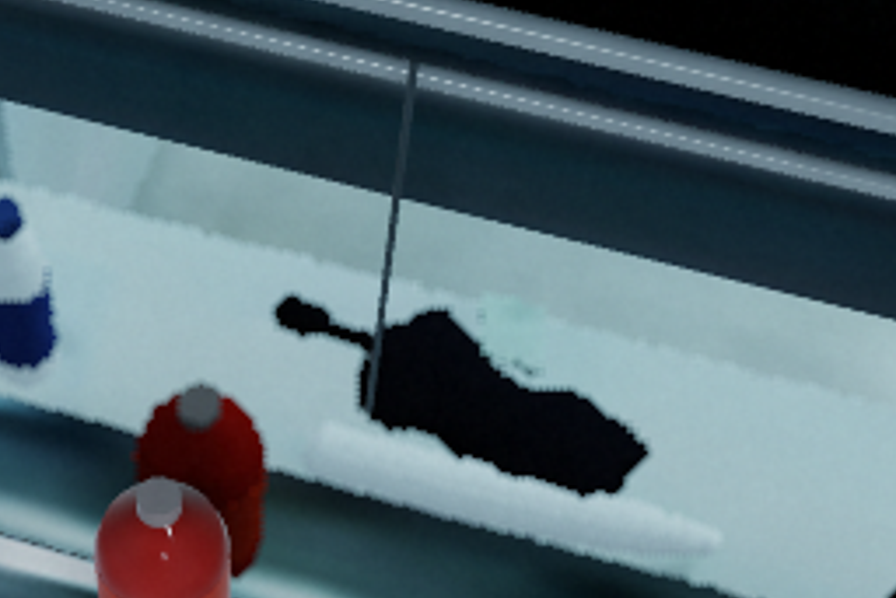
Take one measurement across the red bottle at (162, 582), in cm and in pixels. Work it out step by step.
Actual size ≈ 9.7 cm
Endpoints: (98, 582), (230, 582)
Apparent size = 230 - 98 = 132 px
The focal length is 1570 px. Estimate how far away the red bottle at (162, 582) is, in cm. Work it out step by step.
Depth = focal length * actual size / apparent size = 1570 * 9.7 / 132 = 115.4 cm
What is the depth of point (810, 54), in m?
1.673
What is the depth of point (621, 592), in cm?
111.3
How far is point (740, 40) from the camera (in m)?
1.685
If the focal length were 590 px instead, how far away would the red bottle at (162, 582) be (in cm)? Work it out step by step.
Depth = focal length * actual size / apparent size = 590 * 9.7 / 132 = 43.4 cm
